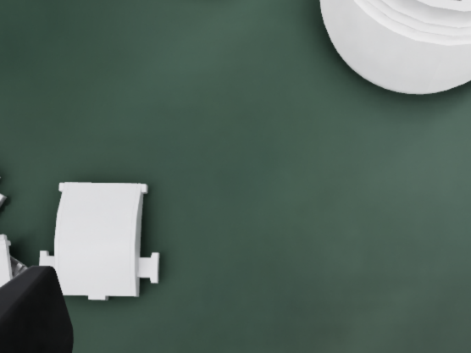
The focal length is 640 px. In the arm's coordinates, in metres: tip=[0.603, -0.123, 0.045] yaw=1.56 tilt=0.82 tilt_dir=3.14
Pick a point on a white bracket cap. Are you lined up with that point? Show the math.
White bracket cap: pixel (84, 211)
Spot straight below the gripper: (287, 303)
Offset right in the image ~ -0.053 m
Offset up in the image ~ 0.023 m
Image right, in the arm's axes = (cos(yaw), sin(yaw)) = (cos(1.56), sin(1.56)) = (0.011, 1.000)
Image up, in the arm's axes = (-sin(yaw), cos(yaw)) = (-1.000, 0.011)
Move = offset right * image right + offset up * image up = -0.053 * (0.011, 1.000) + 0.023 * (-1.000, 0.011) = (-0.024, -0.053) m
New position = tip + move = (0.603, -0.123) + (-0.024, -0.053) = (0.579, -0.176) m
Length of the move = sqrt((-0.024)**2 + (-0.053)**2) = 0.058 m
Lined up (within 0.02 m)? 0.058 >= 0.02, so no
